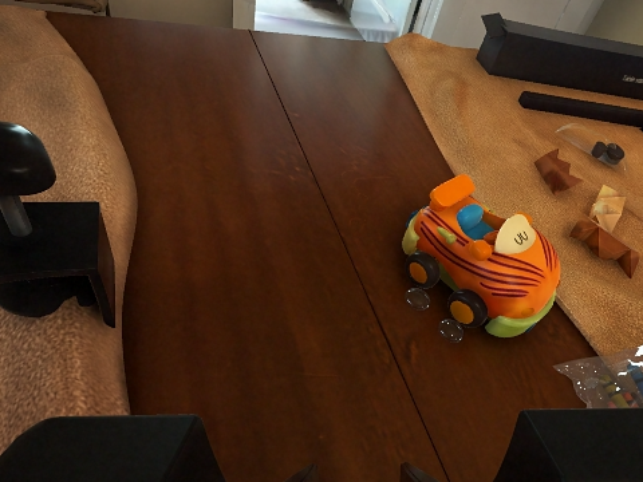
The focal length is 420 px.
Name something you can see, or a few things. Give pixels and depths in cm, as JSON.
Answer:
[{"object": "black clamp", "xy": [46, 253], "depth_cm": 20.8}, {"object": "orange toy", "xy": [511, 275], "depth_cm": 27.3}]

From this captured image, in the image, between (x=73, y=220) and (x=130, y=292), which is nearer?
(x=73, y=220)

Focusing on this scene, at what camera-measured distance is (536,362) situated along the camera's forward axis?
0.294 meters

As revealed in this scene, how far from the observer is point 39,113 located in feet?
1.167

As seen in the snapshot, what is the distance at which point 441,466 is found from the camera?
0.235 m

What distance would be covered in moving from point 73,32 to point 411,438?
562 millimetres

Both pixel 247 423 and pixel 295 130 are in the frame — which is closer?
pixel 247 423

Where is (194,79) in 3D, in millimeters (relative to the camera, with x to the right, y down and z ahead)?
(-141, -182, 491)

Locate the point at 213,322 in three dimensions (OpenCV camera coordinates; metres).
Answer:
(-0.068, 0.052, 0.278)

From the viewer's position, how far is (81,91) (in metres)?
0.370

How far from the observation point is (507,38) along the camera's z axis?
23.76 inches

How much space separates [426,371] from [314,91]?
1.229 ft

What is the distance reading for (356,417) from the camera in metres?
0.248

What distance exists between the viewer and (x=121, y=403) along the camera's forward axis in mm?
219

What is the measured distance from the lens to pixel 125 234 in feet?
0.955

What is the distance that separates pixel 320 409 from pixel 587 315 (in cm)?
23.1

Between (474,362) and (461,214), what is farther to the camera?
(461,214)

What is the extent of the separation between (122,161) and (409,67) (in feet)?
1.417
